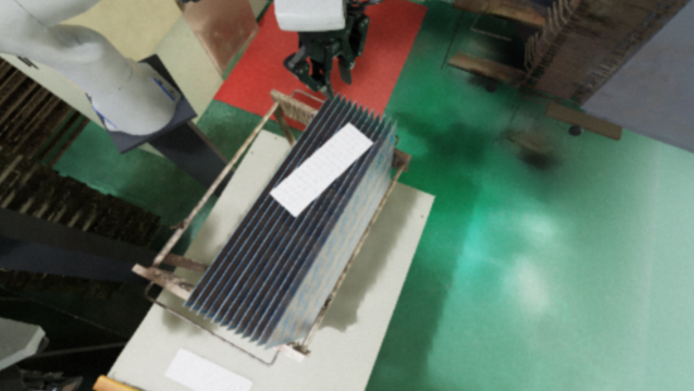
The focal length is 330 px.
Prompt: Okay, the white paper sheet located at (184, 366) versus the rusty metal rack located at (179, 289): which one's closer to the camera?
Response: the rusty metal rack

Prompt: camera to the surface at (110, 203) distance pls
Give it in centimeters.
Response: around 159.8 cm

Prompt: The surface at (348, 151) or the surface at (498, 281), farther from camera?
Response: the surface at (498, 281)

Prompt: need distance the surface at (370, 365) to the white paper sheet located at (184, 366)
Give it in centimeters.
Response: around 47.8 cm

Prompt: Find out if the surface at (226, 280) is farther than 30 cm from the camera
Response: yes

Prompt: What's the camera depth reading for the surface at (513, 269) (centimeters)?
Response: around 168.4 cm

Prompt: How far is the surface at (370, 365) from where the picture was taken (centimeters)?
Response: around 87.7 cm

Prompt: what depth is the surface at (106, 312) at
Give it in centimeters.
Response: around 179.0 cm

